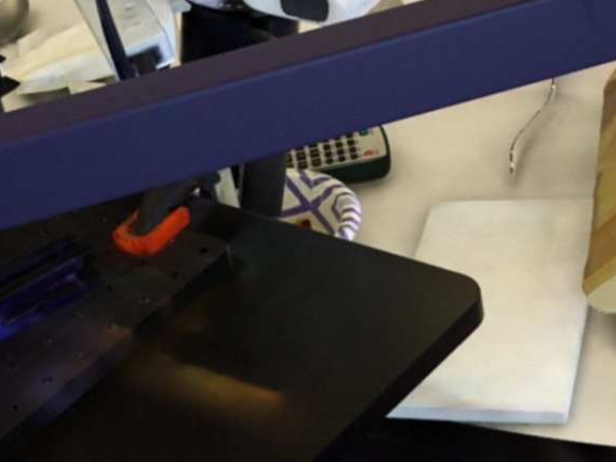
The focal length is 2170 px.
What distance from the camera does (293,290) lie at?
1173 millimetres

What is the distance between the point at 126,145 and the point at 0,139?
1.32 inches

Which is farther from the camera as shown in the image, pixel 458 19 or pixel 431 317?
pixel 431 317

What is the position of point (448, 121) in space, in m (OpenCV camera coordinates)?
(0.103, -0.080, 1.583)

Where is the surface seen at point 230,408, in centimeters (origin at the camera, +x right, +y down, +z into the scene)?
(-3.9, 8.9, 109.6)

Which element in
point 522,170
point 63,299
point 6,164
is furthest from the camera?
point 522,170

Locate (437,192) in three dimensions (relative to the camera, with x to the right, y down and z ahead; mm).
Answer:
(89, -27, 1504)

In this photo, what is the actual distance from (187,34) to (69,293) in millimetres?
238

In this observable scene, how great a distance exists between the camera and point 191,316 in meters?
1.17

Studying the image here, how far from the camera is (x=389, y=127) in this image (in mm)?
1590

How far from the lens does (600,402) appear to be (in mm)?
1276

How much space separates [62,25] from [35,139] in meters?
1.24

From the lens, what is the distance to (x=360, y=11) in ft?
4.27

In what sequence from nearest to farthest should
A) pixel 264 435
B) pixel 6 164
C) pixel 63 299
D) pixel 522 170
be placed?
pixel 6 164
pixel 264 435
pixel 63 299
pixel 522 170

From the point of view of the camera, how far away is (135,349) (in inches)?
45.39

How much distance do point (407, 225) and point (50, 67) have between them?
14.97 inches

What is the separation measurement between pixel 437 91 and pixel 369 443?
191.9 centimetres

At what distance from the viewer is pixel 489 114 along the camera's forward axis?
158.0 centimetres

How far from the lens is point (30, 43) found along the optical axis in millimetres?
1797

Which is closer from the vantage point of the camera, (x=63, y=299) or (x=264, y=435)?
(x=264, y=435)

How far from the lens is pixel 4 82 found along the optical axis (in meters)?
1.39

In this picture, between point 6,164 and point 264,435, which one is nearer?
point 6,164

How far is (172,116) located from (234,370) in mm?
544
